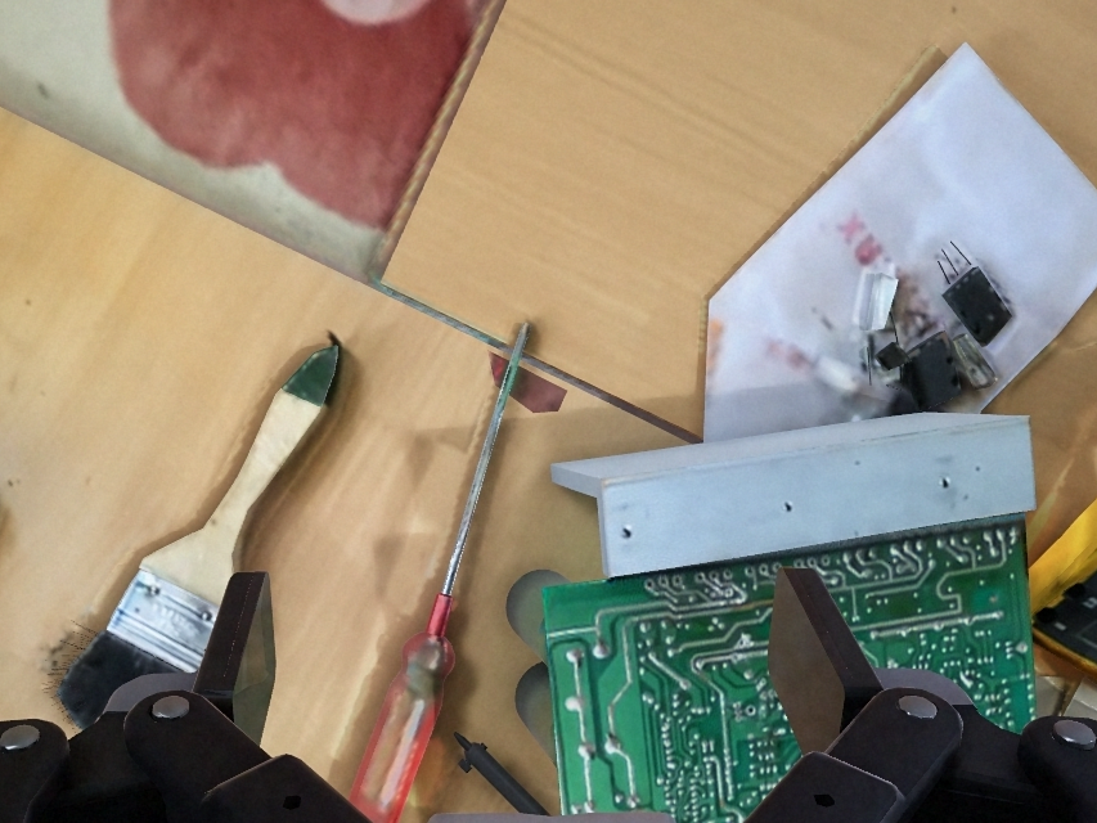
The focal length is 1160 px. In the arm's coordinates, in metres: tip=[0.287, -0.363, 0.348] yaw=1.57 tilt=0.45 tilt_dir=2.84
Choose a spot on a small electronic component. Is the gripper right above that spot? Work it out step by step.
Small electronic component: pixel (965, 351)
Going straight down, the gripper lands at: (378, 509)
Gap right in the image ≈ 0.288 m
Gap up in the image ≈ 0.076 m
Image right, in the arm's axes = (cos(yaw), sin(yaw)) = (cos(1.57), sin(1.57)) = (0.001, 1.000)
Image up, in the arm's axes = (-sin(yaw), cos(yaw)) = (-1.000, 0.001)
Move = gap right × image right + gap up × image up = 0.288 × (0.001, 1.000) + 0.076 × (-1.000, 0.001) = (-0.076, 0.288) m
Target = tip + move = (0.287, -0.363) + (-0.076, 0.288) = (0.211, -0.075) m
Length of the move = √((-0.076)² + 0.288²) = 0.298 m
Lined up (within 0.02 m)? 0.298 ≥ 0.02, so no
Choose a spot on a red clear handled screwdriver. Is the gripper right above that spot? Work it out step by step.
Red clear handled screwdriver: pixel (423, 691)
Going straight down, the gripper lands at: (378, 509)
Gap right in the image ≈ 0.019 m
Gap up in the image ≈ -0.080 m
Image right, in the arm's axes = (cos(yaw), sin(yaw)) = (cos(1.57), sin(1.57)) = (0.001, 1.000)
Image up, in the arm's axes = (-sin(yaw), cos(yaw)) = (-1.000, 0.001)
Move = gap right × image right + gap up × image up = 0.019 × (0.001, 1.000) + (-0.080) × (-1.000, 0.001) = (0.080, 0.019) m
Target = tip + move = (0.287, -0.363) + (0.080, 0.019) = (0.367, -0.344) m
Length of the move = √(0.080² + 0.019²) = 0.082 m
Lined up (within 0.02 m)? 0.082 ≥ 0.02, so no
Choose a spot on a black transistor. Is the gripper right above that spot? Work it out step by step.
Black transistor: pixel (980, 295)
Going straight down, the gripper lands at: (378, 509)
Gap right in the image ≈ 0.297 m
Gap up in the image ≈ 0.104 m
Image right, in the arm's axes = (cos(yaw), sin(yaw)) = (cos(1.57), sin(1.57)) = (0.001, 1.000)
Image up, in the arm's axes = (-sin(yaw), cos(yaw)) = (-1.000, 0.001)
Move = gap right × image right + gap up × image up = 0.297 × (0.001, 1.000) + 0.104 × (-1.000, 0.001) = (-0.104, 0.297) m
Target = tip + move = (0.287, -0.363) + (-0.104, 0.297) = (0.183, -0.066) m
Length of the move = √((-0.104)² + 0.297²) = 0.315 m
Lined up (within 0.02 m)? 0.315 ≥ 0.02, so no
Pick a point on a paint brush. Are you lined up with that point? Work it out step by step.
Paint brush: pixel (170, 592)
Going straight down, the gripper lands at: (378, 509)
Gap right in the image ≈ -0.092 m
Gap up in the image ≈ -0.035 m
Image right, in the arm's axes = (cos(yaw), sin(yaw)) = (cos(1.57), sin(1.57)) = (0.001, 1.000)
Image up, in the arm's axes = (-sin(yaw), cos(yaw)) = (-1.000, 0.001)
Move = gap right × image right + gap up × image up = -0.092 × (0.001, 1.000) + (-0.035) × (-1.000, 0.001) = (0.035, -0.092) m
Target = tip + move = (0.287, -0.363) + (0.035, -0.092) = (0.322, -0.455) m
Length of the move = √(0.035² + (-0.092)²) = 0.098 m
Lined up (within 0.02 m)? 0.098 ≥ 0.02, so no
